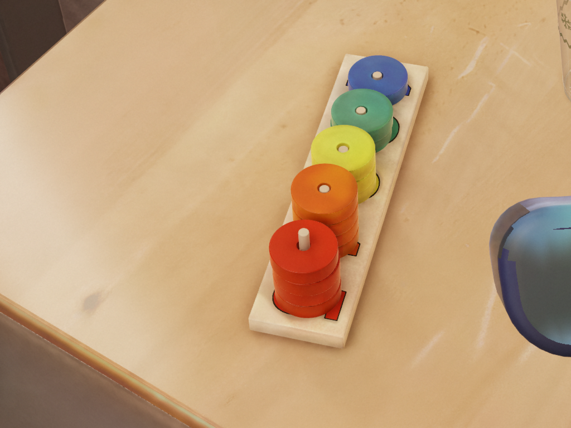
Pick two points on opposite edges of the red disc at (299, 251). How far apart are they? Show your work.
Real span ≈ 3.7 cm
Edges: (269, 251), (338, 251)
Span in pixels = 338 - 269 = 69 px
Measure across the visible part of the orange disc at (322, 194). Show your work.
Real span ≈ 3.6 cm
Edges: (291, 194), (357, 194)
Span in pixels = 357 - 291 = 66 px
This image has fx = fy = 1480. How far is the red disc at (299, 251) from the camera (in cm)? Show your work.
Distance = focal length × real span / span in pixels = 1480 × 3.7 / 69 = 79.4 cm
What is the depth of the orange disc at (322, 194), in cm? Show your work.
Distance = focal length × real span / span in pixels = 1480 × 3.6 / 66 = 80.7 cm
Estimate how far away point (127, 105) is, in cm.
93.5
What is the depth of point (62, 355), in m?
0.843
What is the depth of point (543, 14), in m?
0.969
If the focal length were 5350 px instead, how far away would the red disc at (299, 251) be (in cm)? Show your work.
Distance = focal length × real span / span in pixels = 5350 × 3.7 / 69 = 286.9 cm
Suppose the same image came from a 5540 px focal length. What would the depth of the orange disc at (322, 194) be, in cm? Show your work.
Distance = focal length × real span / span in pixels = 5540 × 3.6 / 66 = 302.2 cm
